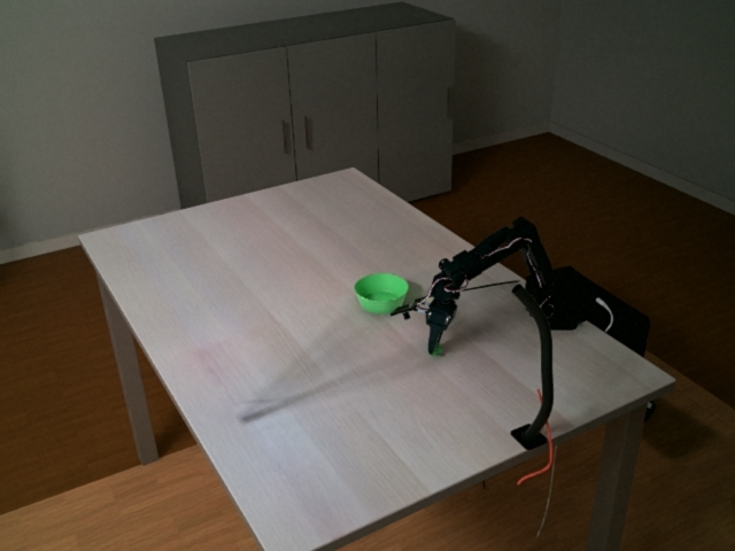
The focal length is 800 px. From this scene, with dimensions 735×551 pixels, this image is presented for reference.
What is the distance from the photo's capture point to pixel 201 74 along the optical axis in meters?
2.99

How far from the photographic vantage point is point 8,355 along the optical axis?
282.7cm

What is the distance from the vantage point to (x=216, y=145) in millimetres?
3141

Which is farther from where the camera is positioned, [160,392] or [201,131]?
[201,131]

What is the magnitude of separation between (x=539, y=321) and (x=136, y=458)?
5.123 feet

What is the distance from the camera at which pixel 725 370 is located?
2.65 meters

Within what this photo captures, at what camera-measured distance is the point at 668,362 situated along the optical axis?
105.94 inches

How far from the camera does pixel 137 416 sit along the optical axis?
7.344 ft

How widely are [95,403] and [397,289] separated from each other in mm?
1338

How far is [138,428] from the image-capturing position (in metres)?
2.26

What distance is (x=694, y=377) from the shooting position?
261.8 cm

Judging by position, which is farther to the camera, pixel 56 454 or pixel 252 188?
pixel 252 188

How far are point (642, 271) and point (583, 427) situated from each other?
201.4 cm

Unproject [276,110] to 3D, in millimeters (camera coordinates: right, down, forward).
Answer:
(-367, -663, 3202)

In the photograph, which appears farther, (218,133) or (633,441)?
(218,133)

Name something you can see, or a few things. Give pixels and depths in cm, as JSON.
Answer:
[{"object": "green bowl", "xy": [369, 294], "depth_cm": 172.5}]

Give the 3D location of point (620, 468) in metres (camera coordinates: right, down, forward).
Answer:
(0.497, 0.380, 1.563)

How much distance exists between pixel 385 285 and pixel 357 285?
68 mm
